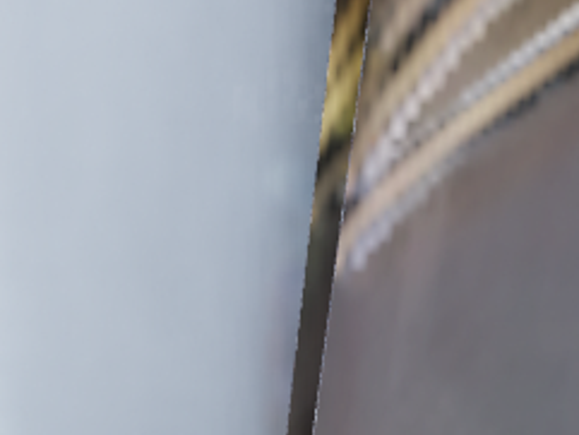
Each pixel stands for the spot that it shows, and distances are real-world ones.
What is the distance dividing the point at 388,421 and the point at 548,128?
0.029m

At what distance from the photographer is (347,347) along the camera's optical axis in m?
0.159

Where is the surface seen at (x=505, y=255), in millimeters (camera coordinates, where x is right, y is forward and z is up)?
(19, 158, -3)

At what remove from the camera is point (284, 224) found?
187 millimetres

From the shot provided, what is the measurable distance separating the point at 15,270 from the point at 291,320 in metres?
0.029

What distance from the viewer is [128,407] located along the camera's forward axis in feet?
0.626

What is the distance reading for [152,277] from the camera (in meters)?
0.187

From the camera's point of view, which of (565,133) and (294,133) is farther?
(294,133)

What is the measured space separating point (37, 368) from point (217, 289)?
0.021 metres

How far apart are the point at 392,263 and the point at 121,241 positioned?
0.039m

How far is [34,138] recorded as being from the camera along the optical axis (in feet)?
0.598

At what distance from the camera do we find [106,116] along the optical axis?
182mm

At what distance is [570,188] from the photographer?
0.157 metres

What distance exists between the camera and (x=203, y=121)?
0.601ft

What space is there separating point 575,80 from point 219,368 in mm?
55

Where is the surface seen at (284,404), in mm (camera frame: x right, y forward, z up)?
(-1, 192, -20)

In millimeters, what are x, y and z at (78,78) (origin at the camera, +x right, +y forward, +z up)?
(-21, 181, 14)

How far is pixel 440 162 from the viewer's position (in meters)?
0.155

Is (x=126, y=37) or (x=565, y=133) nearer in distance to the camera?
(x=565, y=133)
